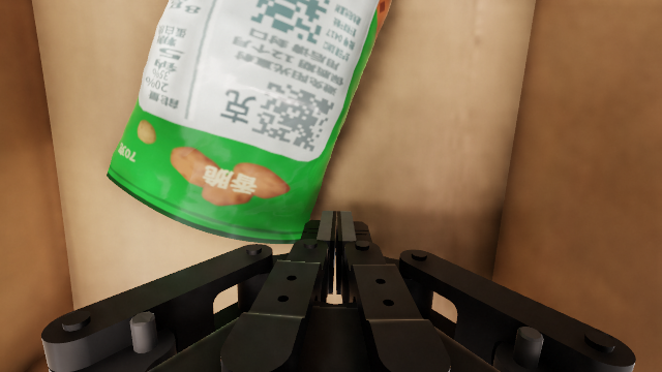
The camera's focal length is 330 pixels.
[request] Which is nearer the fingertip pads, pixel (29, 86) or pixel (470, 152)? Return JSON.
[reply] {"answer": "pixel (470, 152)"}
[request] I want to know the distance between the gripper fingertips and pixel (286, 197). I need it in centimeters. Return JSON.
[reply] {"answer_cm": 3.0}
